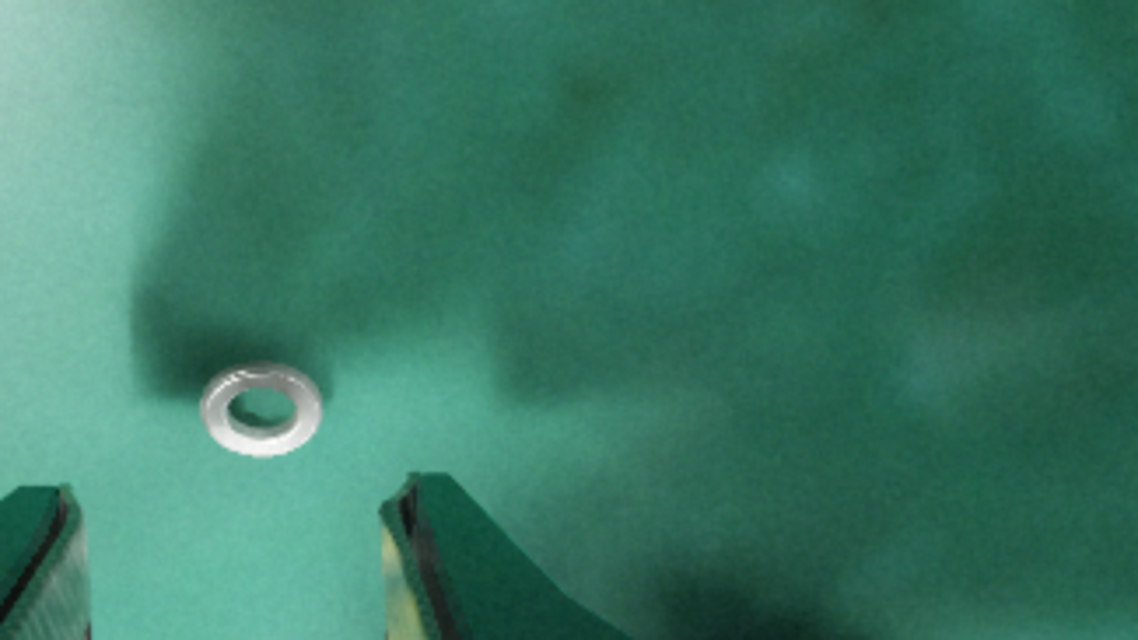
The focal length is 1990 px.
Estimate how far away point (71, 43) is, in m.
0.151
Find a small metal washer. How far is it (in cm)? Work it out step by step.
Pixel: (288, 375)
Endpoints: (199, 407), (322, 407)
Size in pixels = 322 − 199 = 123 px
Real size ≈ 1.1 cm
Distance from the camera = focal length × real size / size in pixels = 1990 × 1.1 / 123 = 17.8 cm
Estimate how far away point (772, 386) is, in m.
0.173
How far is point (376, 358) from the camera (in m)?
0.171
